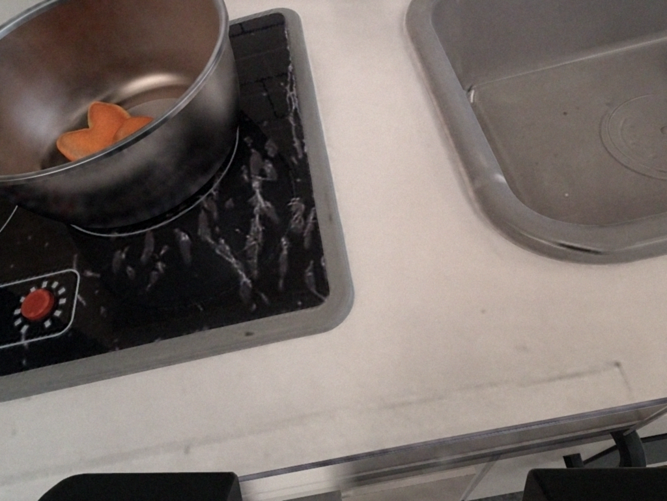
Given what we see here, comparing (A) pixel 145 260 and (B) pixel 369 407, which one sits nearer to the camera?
(B) pixel 369 407

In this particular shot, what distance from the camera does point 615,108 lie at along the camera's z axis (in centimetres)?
26.2

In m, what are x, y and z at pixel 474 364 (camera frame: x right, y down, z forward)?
(0.043, 0.035, 0.142)

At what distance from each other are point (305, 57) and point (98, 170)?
0.125 m

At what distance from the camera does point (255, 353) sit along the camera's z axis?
157 mm

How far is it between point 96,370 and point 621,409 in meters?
0.158

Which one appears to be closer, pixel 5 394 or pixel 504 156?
pixel 5 394

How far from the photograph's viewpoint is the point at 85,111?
0.233 meters

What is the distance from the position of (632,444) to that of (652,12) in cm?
24.2

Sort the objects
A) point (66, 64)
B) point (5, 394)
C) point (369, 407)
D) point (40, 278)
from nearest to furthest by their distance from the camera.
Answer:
point (369, 407), point (5, 394), point (40, 278), point (66, 64)

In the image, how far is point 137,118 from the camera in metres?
0.191

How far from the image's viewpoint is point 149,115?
0.227 m

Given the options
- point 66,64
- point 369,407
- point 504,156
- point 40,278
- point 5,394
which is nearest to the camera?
point 369,407

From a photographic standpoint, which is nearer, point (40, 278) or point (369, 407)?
point (369, 407)

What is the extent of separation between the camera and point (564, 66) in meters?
0.286

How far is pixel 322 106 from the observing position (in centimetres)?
21.6

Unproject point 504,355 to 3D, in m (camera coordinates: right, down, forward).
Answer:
(0.052, 0.032, 0.141)

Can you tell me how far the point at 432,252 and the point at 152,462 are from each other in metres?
0.115

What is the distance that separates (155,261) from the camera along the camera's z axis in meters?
0.181

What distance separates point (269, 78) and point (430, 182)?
0.102 m

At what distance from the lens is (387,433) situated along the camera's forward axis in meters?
0.136

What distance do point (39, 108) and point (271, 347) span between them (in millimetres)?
167

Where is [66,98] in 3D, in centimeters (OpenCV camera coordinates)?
(-13.1, -7.5, 22.7)
